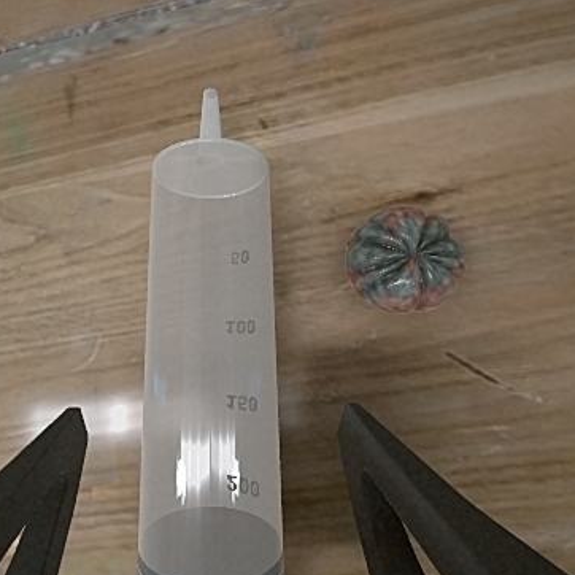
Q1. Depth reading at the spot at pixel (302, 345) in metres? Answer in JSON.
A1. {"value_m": 0.154}

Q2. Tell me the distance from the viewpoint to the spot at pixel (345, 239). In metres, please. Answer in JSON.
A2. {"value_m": 0.161}

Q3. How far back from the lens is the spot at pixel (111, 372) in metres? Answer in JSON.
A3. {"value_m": 0.143}

